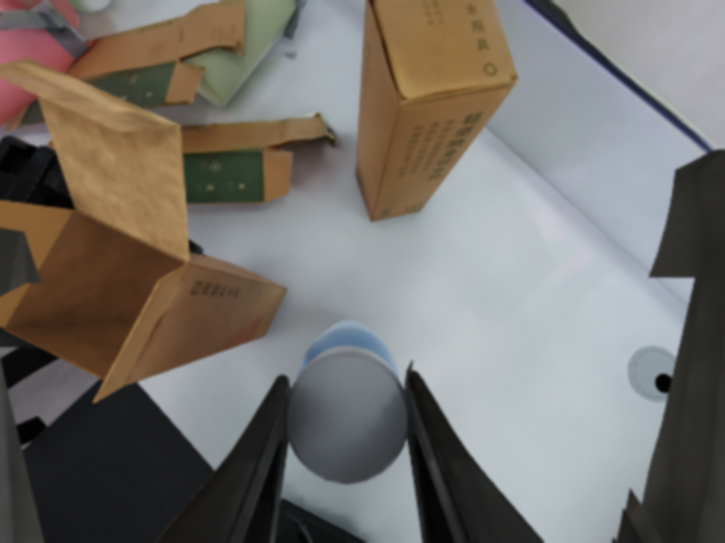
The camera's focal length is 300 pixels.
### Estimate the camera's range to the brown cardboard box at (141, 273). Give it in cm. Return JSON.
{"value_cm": 18.5}

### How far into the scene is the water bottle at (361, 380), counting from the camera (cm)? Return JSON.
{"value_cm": 10.4}

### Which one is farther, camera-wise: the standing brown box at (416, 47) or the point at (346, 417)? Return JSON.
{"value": "standing brown box at (416, 47)"}

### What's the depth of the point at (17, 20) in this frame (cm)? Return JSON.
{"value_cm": 28.3}

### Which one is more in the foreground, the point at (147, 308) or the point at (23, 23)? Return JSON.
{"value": "point at (147, 308)"}

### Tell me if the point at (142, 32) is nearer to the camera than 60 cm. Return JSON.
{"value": true}

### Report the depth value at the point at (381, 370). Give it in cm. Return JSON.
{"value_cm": 10.4}

